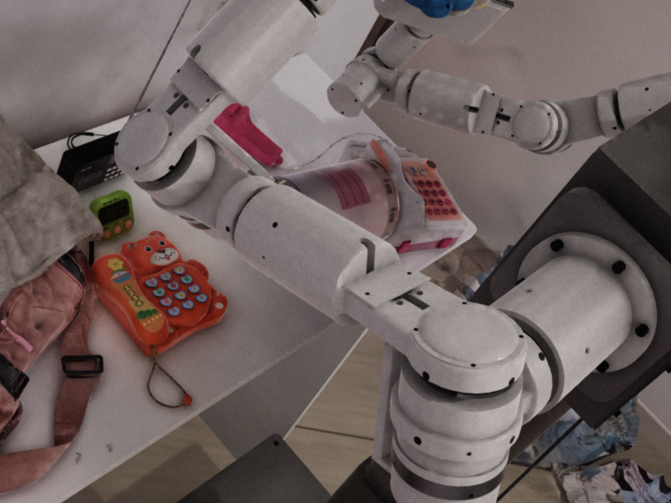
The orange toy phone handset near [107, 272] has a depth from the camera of 1.29 m.
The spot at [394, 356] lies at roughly 0.78 m from the camera.
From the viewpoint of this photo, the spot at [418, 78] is 1.45 m away.
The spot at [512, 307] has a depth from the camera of 0.81 m.
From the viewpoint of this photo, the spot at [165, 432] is 1.26 m away.
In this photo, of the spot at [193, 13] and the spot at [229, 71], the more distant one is the spot at [193, 13].
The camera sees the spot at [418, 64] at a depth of 2.99 m.
